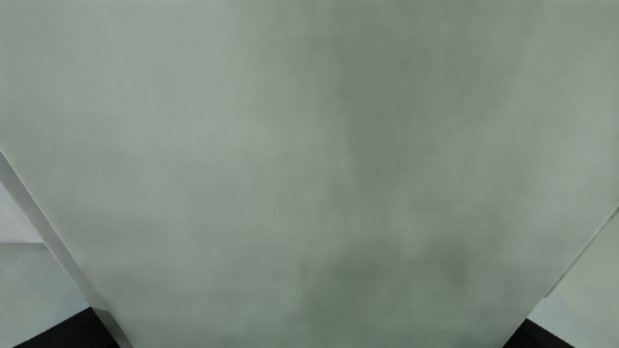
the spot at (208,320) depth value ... 6.1 centimeters
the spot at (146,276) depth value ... 5.2 centimeters
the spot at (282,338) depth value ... 6.7 centimeters
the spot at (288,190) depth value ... 4.2 centimeters
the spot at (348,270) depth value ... 5.3 centimeters
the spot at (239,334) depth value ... 6.5 centimeters
